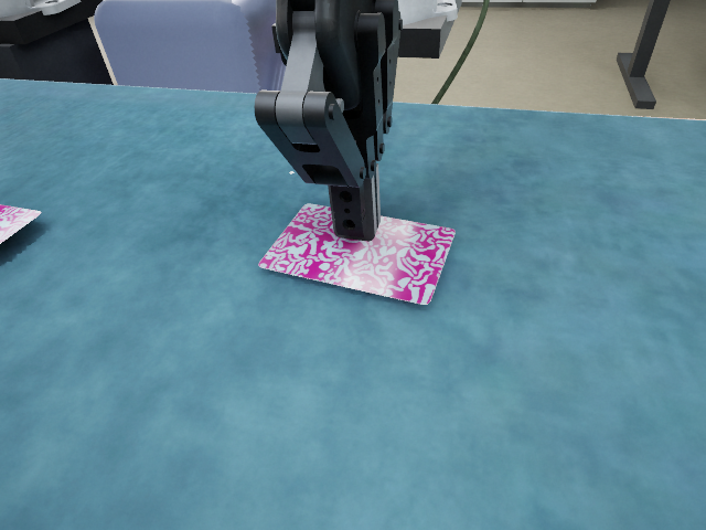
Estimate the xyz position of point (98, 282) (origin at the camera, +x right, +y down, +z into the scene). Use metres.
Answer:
(-0.127, 0.009, 0.239)

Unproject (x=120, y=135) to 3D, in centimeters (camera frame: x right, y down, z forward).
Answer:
(-17.8, -10.0, 36.6)

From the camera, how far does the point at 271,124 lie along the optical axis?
156 mm

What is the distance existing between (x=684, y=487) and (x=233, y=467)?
0.145m

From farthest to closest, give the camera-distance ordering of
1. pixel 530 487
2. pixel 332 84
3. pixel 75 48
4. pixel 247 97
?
pixel 75 48
pixel 247 97
pixel 332 84
pixel 530 487

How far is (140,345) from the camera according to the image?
206mm

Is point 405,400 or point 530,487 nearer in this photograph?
point 530,487

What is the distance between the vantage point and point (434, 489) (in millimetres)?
153

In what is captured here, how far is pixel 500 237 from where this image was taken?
0.809ft

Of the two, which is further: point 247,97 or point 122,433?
point 247,97

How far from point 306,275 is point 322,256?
0.050ft

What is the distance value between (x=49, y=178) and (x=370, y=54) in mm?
258

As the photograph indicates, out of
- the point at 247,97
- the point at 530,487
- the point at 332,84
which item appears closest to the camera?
the point at 530,487

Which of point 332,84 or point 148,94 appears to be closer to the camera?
point 332,84

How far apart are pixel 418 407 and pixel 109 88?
1.393 ft

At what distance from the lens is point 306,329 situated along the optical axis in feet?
0.680

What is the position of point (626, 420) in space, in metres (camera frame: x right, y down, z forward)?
(0.096, 0.054, 0.167)

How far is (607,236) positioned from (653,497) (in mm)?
133

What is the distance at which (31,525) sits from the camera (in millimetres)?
152

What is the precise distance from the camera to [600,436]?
6.43 inches

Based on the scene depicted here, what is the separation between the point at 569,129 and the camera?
1.086 ft

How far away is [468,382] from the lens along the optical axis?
182mm
